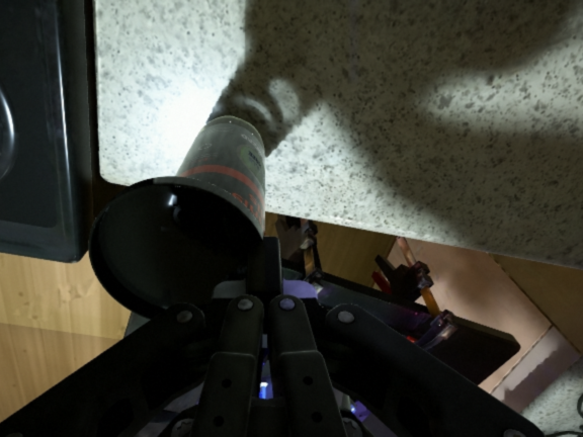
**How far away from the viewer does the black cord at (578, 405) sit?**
66 cm

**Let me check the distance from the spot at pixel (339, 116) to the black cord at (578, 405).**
69 cm

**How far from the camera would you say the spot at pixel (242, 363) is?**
9 cm

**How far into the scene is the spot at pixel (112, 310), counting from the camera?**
164 cm

